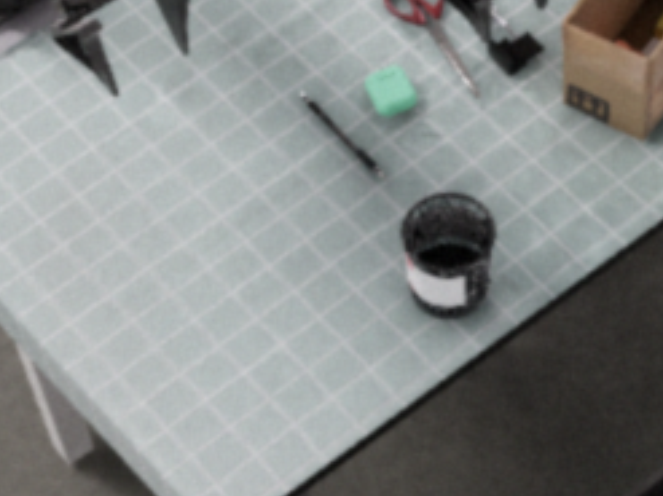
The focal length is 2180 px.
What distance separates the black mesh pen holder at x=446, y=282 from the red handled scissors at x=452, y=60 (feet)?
1.1 ft
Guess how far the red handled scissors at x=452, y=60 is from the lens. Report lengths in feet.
7.5 ft
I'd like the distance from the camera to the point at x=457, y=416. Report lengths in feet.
9.5 ft
